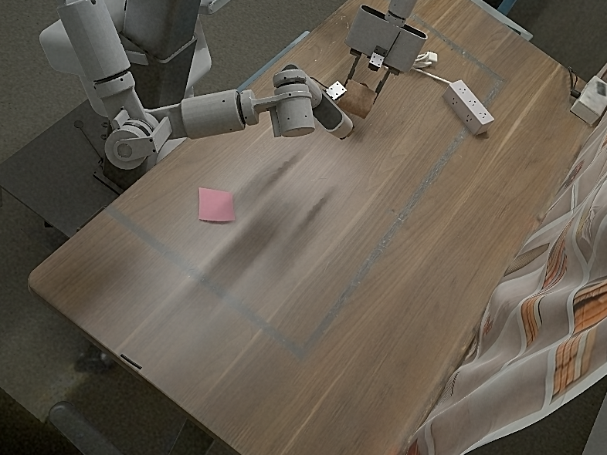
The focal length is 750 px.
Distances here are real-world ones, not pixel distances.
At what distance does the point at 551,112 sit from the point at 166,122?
3.869ft

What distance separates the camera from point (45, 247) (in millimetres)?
2222

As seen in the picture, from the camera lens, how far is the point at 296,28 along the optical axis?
126.08 inches

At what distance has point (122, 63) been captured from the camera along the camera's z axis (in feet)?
3.97

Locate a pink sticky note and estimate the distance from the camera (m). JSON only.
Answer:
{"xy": [211, 200], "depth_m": 1.571}

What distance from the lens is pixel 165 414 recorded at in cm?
219.4

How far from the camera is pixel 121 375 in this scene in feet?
7.28

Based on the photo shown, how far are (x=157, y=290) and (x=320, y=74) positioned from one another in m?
0.73

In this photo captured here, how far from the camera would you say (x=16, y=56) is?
271.2cm

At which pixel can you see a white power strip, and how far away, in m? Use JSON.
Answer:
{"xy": [466, 102], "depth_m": 1.887}

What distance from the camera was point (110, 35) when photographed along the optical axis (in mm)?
1192

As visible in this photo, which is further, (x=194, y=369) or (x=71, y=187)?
(x=71, y=187)

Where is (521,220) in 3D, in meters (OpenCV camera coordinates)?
(0.524, -0.018, 1.796)

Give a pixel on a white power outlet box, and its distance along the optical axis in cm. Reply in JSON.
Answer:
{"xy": [591, 106], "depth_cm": 202.4}

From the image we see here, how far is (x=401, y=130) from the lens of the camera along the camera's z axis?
72.33 inches

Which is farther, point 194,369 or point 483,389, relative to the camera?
point 194,369

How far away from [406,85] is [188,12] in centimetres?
58.1

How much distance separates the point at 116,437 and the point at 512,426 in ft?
4.63

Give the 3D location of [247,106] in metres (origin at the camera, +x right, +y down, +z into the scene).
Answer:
(-0.094, -0.204, 1.274)

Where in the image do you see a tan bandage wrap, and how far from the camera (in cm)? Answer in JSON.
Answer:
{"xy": [357, 100], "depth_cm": 171.5}

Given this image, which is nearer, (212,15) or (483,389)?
(483,389)
